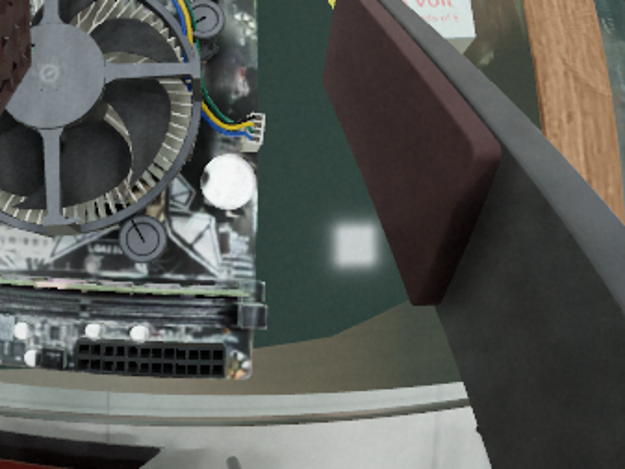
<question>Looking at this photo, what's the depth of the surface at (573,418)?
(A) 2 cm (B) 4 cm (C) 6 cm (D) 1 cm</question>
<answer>(B) 4 cm</answer>
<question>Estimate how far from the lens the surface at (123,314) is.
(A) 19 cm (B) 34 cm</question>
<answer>(A) 19 cm</answer>
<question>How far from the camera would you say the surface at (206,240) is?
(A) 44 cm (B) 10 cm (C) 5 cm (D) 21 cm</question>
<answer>(D) 21 cm</answer>
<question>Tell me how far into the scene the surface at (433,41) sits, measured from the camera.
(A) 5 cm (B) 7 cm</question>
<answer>(B) 7 cm</answer>
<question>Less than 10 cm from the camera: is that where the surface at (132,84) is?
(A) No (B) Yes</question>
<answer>(A) No</answer>
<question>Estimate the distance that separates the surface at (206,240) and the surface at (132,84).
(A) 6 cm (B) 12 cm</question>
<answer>(A) 6 cm</answer>
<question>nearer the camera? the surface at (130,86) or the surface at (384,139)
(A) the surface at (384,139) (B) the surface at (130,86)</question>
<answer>(A) the surface at (384,139)</answer>
